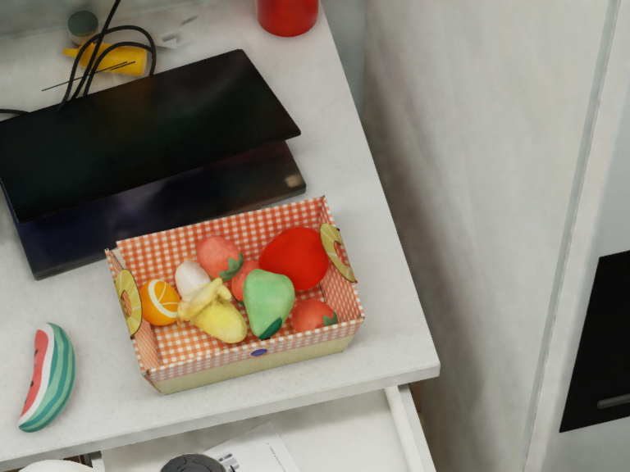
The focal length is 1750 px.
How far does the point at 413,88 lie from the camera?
2235 millimetres

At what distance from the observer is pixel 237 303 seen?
2.11 meters

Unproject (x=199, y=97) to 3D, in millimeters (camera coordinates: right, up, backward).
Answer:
(-146, 175, -2222)

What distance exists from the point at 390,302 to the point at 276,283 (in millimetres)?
175

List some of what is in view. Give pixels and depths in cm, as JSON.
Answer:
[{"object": "watermelon toy", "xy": [54, 365], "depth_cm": 201.4}, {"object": "pinkish red toy", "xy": [218, 255], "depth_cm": 204.7}, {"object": "yellow toy", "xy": [218, 315], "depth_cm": 203.8}, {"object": "green toy", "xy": [267, 290], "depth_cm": 200.8}]

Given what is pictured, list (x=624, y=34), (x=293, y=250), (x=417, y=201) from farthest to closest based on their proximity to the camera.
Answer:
(x=417, y=201) > (x=293, y=250) > (x=624, y=34)

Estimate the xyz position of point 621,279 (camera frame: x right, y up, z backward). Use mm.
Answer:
(295, -41, -1689)

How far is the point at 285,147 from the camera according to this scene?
222.7 cm

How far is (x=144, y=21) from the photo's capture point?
7.739 feet

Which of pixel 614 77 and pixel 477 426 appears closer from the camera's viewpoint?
pixel 614 77

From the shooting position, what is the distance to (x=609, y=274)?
5.499 feet

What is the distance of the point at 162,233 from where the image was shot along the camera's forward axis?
2.06 metres

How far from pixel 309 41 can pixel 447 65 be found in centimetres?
36.0

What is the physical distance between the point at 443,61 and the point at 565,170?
0.43 meters

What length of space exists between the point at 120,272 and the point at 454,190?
421 mm

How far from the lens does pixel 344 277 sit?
2.01 meters

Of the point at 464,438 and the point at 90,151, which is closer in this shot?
the point at 90,151

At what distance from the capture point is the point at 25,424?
2.01 m
